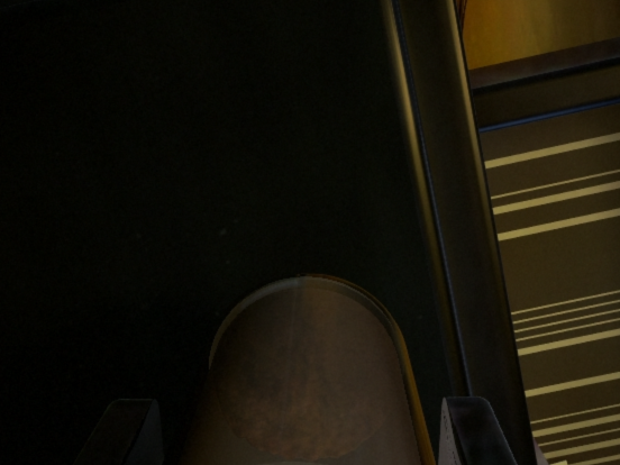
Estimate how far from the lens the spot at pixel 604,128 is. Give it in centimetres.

38.3

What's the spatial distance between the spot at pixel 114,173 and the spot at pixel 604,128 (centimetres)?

27.6

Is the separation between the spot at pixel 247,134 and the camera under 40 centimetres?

yes

